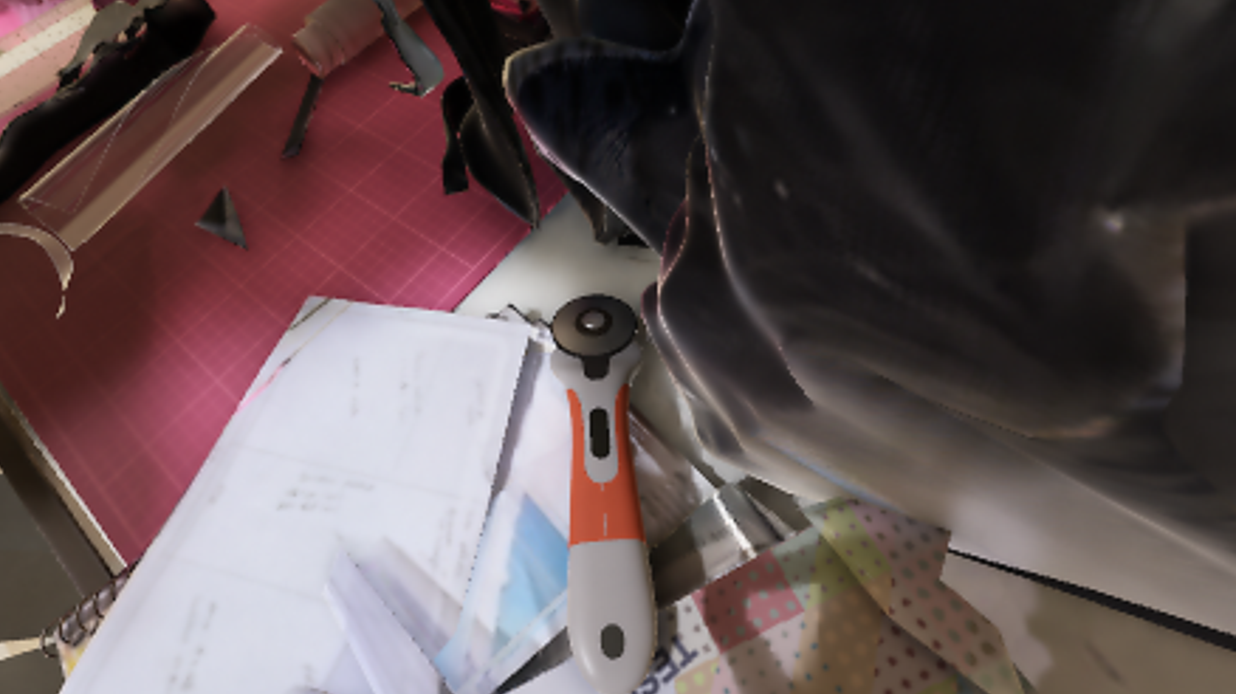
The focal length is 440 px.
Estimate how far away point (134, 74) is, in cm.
39.5
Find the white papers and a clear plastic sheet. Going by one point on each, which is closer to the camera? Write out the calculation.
White papers: pixel (396, 452), depth ≈ 21.8 cm
Clear plastic sheet: pixel (80, 184), depth ≈ 33.4 cm
Compare the depths: 21.8 < 33.4
Closer: white papers
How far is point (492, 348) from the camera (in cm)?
23.6
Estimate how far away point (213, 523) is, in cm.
21.0
